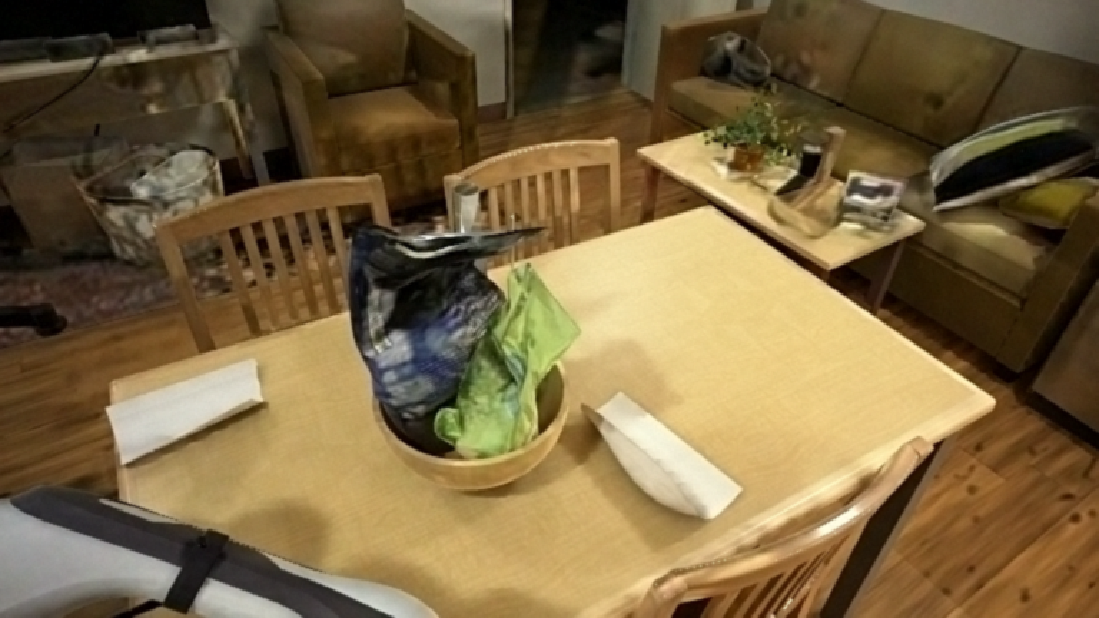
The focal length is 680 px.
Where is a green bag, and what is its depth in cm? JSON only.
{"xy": [494, 422], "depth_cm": 92.5}
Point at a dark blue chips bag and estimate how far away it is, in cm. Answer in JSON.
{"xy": [407, 332], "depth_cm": 91.6}
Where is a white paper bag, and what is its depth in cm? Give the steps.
Pixel: (634, 434)
Opposite edges: (588, 406), (720, 512)
Span in pixels = sqrt((720 - 588)^2 + (512 - 406)^2) = 169 px
Physical span ≈ 24.1 cm
Distance = focal length * physical span / span in pixels = 680 * 24.1 / 169 = 97.0 cm
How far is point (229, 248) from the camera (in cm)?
145.4
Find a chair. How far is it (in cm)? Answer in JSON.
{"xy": [600, 152], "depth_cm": 169.7}
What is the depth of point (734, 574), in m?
0.776
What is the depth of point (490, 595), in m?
0.859
